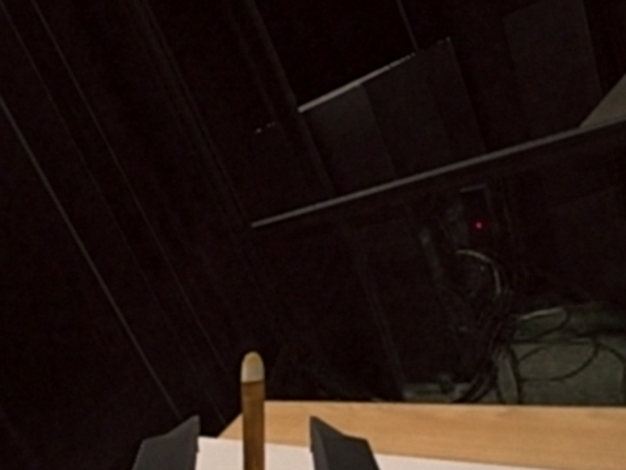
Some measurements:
range to the surface at x=80, y=447 ... 5 feet
range to the surface at x=398, y=83 ... 6 feet
range to the surface at x=420, y=336 ... 6 feet
range to the surface at x=542, y=30 ... 6 feet
range to the surface at x=172, y=80 ... 5 feet
range to the surface at x=471, y=326 ... 7 feet
the surface at x=471, y=326–the surface at x=361, y=458 distance ... 6 feet
nearer item, the surface at x=361, y=458 vs the brush @ x=255, y=393 ... The surface at x=361, y=458
